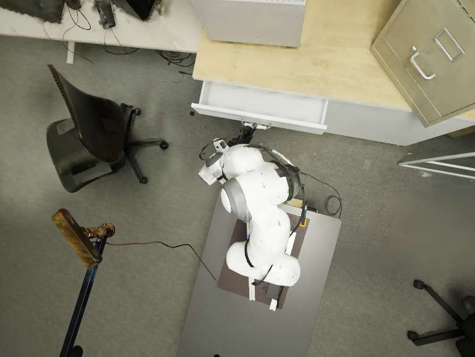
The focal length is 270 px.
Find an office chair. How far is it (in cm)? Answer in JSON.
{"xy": [83, 144], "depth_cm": 128.1}
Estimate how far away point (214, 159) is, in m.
1.055
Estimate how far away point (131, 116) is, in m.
2.130
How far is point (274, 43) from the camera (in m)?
1.091
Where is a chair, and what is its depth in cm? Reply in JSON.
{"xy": [467, 330], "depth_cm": 139.9}
